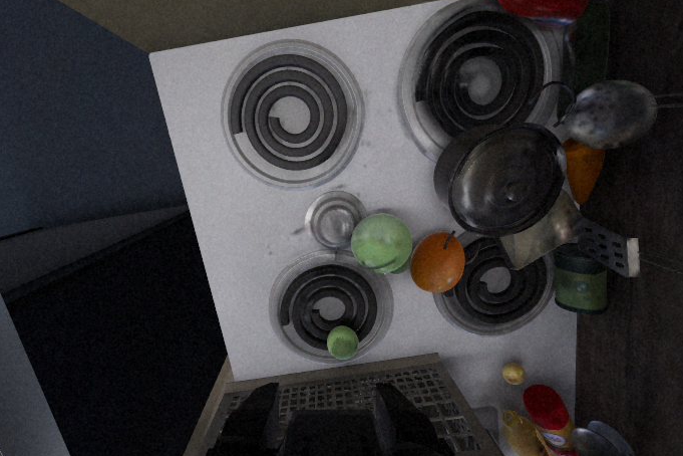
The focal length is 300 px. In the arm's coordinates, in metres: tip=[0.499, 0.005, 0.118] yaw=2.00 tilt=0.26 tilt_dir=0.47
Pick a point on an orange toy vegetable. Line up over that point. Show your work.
Orange toy vegetable: pixel (449, 268)
Spot straight below the gripper: (322, 286)
Offset right in the picture: about 0.107 m
Offset up in the picture: about 0.037 m
Picture right, in the arm's axes = (cos(yaw), sin(yaw)) = (cos(2.00), sin(2.00)) = (-0.416, 0.909)
Picture up, in the arm's axes = (-sin(yaw), cos(yaw)) = (-0.909, -0.416)
Move = offset right * picture right + offset up * picture up = 0.107 * (-0.416, 0.909) + 0.037 * (-0.909, -0.416) = (-0.078, 0.082) m
Target = tip + move = (0.499, 0.005) + (-0.078, 0.082) = (0.421, 0.087) m
Distance to move = sqrt((-0.078)^2 + 0.082^2) = 0.113 m
Already lined up (within 0.02 m)? 0.113 >= 0.02, so no
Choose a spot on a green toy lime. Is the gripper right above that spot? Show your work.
Green toy lime: pixel (339, 344)
Spot straight below the gripper: (322, 286)
Offset right in the picture: about 0.015 m
Offset up in the picture: about -0.038 m
Picture right, in the arm's axes = (cos(yaw), sin(yaw)) = (cos(2.00), sin(2.00)) = (-0.416, 0.909)
Picture up, in the arm's axes = (-sin(yaw), cos(yaw)) = (-0.909, -0.416)
Move = offset right * picture right + offset up * picture up = 0.015 * (-0.416, 0.909) + (-0.038) * (-0.909, -0.416) = (0.028, 0.029) m
Target = tip + move = (0.499, 0.005) + (0.028, 0.029) = (0.527, 0.034) m
Distance to move = sqrt(0.028^2 + 0.029^2) = 0.040 m
Lined up (within 0.02 m)? 0.040 >= 0.02, so no
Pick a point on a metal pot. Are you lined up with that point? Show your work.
Metal pot: pixel (449, 156)
Spot straight below the gripper: (322, 286)
Offset right in the picture: about 0.105 m
Offset up in the picture: about 0.129 m
Picture right, in the arm's axes = (cos(yaw), sin(yaw)) = (cos(2.00), sin(2.00)) = (-0.416, 0.909)
Picture up, in the arm's axes = (-sin(yaw), cos(yaw)) = (-0.909, -0.416)
Move = offset right * picture right + offset up * picture up = 0.105 * (-0.416, 0.909) + 0.129 * (-0.909, -0.416) = (-0.161, 0.042) m
Target = tip + move = (0.499, 0.005) + (-0.161, 0.042) = (0.338, 0.047) m
Distance to move = sqrt((-0.161)^2 + 0.042^2) = 0.166 m
Lined up (within 0.02 m)? 0.166 >= 0.02, so no
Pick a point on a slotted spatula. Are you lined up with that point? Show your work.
Slotted spatula: pixel (626, 248)
Spot straight below the gripper: (322, 286)
Offset right in the picture: about 0.222 m
Offset up in the picture: about 0.064 m
Picture right, in the arm's axes = (cos(yaw), sin(yaw)) = (cos(2.00), sin(2.00)) = (-0.416, 0.909)
Picture up, in the arm's axes = (-sin(yaw), cos(yaw)) = (-0.909, -0.416)
Move = offset right * picture right + offset up * picture up = 0.222 * (-0.416, 0.909) + 0.064 * (-0.909, -0.416) = (-0.151, 0.175) m
Target = tip + move = (0.499, 0.005) + (-0.151, 0.175) = (0.348, 0.180) m
Distance to move = sqrt((-0.151)^2 + 0.175^2) = 0.231 m
Lined up (within 0.02 m)? 0.231 >= 0.02, so no
